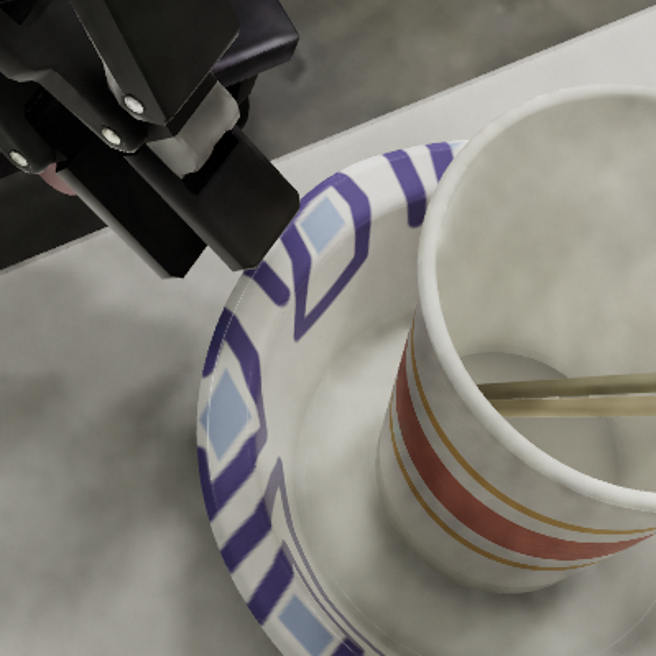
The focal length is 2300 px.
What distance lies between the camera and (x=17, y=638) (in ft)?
1.664

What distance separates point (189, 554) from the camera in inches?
20.56

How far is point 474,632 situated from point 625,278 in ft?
0.291

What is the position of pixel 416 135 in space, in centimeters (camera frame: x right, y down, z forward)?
(2.2, -4.8, 57.4)

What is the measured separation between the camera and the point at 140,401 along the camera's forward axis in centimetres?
53.4

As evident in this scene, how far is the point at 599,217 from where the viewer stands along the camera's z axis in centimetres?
49.2

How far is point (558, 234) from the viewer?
19.62 inches

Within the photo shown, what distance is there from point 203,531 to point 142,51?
13.4 centimetres

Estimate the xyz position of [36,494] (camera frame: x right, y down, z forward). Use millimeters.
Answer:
(-66, 38, 521)

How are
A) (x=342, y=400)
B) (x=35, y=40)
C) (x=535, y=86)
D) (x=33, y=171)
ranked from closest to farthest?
(x=35, y=40) → (x=33, y=171) → (x=342, y=400) → (x=535, y=86)

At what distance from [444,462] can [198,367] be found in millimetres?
92

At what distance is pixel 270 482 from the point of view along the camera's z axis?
1.658 ft

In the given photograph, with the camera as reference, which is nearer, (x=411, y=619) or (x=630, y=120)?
(x=630, y=120)

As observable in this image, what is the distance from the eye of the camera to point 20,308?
53.7 cm

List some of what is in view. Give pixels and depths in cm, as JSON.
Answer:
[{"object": "wooden stirrer", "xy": [531, 408], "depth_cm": 49.6}]

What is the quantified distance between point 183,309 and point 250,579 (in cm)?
8.5

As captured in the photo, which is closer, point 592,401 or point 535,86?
point 592,401

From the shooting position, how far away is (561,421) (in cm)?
54.1
